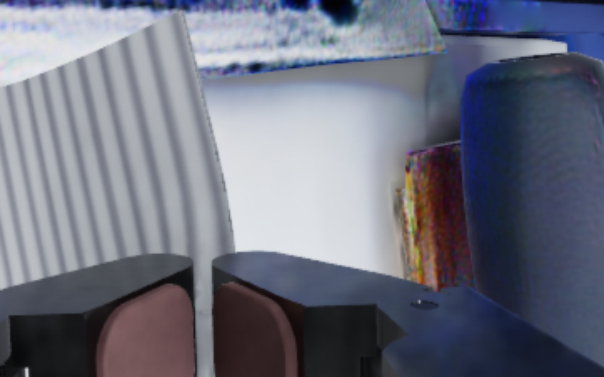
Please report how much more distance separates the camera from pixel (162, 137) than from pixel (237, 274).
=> 5.0cm.
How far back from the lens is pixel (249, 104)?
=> 47.9cm.
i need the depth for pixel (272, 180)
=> 49.6cm.
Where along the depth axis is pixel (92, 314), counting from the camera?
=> 12.5cm.
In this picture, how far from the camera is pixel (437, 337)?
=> 10.8cm.
